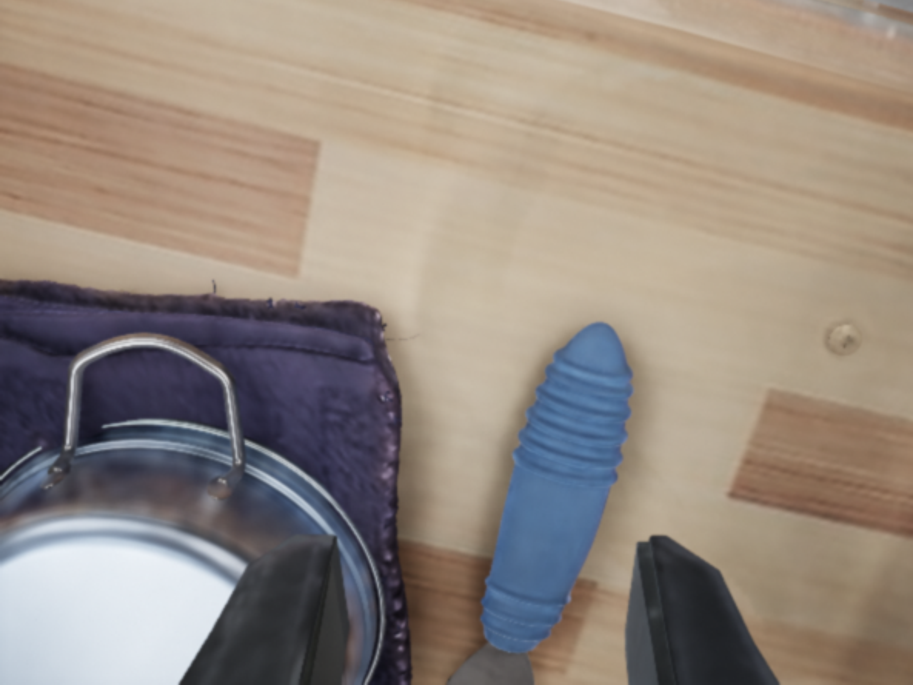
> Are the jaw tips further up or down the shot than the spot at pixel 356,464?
Down
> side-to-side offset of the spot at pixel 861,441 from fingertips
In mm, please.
85 millimetres right
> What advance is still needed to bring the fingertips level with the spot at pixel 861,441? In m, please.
0.063 metres
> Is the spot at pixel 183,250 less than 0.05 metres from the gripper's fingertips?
No
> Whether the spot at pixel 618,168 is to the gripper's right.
Yes
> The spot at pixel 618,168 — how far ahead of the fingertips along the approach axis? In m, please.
0.079 metres
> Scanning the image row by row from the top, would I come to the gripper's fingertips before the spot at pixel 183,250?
No
